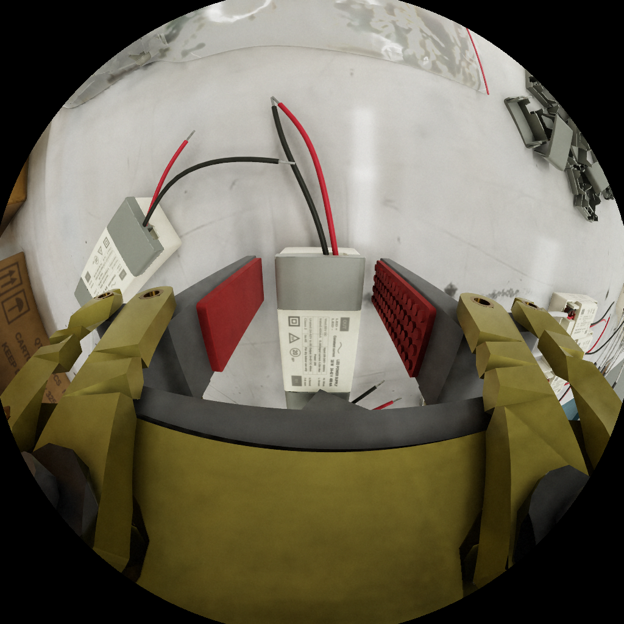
dist pixel (528, 295) to the gray clip-on cover at pixel (338, 280) - 17 cm
deeper of pixel (204, 518) and the gray clip-on cover at pixel (338, 280) - The gray clip-on cover at pixel (338, 280)
depth to the white module at pixel (312, 350) - 11 cm
farther target (pixel (528, 295), pixel (175, 164)) - Pixel (528, 295)
depth of pixel (498, 245) - 11 cm
